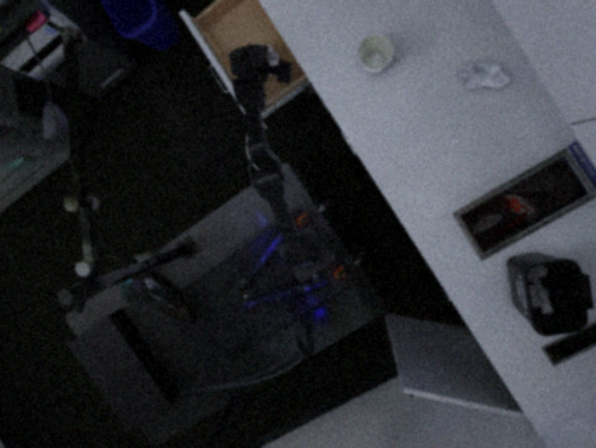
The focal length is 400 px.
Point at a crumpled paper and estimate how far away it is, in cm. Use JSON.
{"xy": [479, 70], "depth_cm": 107.6}
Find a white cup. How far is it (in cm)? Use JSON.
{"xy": [375, 58], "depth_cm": 112.3}
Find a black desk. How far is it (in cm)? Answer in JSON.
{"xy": [230, 284], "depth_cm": 135.7}
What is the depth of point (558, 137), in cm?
108.9
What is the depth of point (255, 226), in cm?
133.1
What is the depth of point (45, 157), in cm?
201.5
